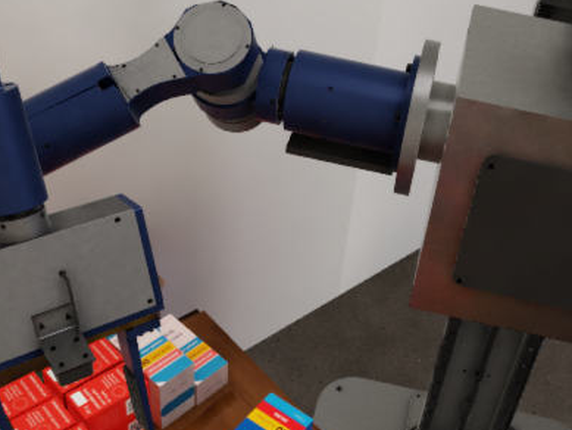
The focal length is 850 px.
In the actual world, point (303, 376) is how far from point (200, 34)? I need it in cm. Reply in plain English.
Around 141.4 centimetres.
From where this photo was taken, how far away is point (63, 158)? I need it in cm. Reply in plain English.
Looks like 77.4 centimetres.
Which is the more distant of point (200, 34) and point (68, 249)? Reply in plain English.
Point (200, 34) is the more distant one.
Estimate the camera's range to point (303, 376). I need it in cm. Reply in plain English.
Roughly 206.9 centimetres from the viewpoint.
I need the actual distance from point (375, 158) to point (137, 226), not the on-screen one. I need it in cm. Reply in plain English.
~30.2 centimetres
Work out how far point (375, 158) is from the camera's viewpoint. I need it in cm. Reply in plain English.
I'd say 84.3 centimetres.
